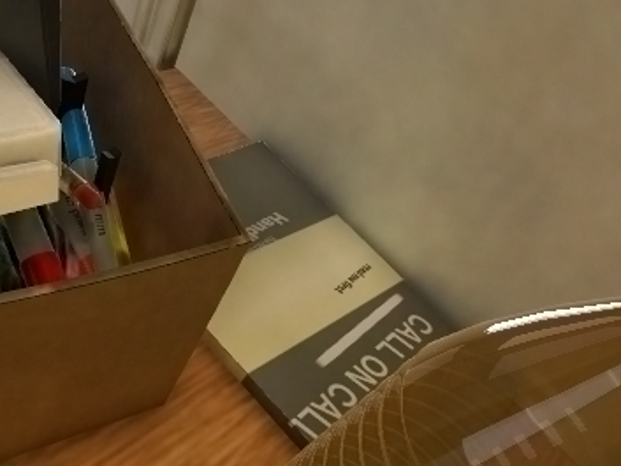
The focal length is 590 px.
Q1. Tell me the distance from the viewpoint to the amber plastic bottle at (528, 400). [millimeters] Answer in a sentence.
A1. The amber plastic bottle at (528, 400) sits about 122 mm away.

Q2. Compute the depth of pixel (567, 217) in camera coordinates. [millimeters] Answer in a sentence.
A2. The camera is 294 mm from pixel (567, 217).

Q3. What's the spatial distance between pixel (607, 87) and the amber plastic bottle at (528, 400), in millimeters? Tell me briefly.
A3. ~188 mm

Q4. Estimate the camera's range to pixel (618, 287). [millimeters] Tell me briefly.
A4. 291 mm.

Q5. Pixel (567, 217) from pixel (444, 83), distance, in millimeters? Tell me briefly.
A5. Somewhere around 85 mm.

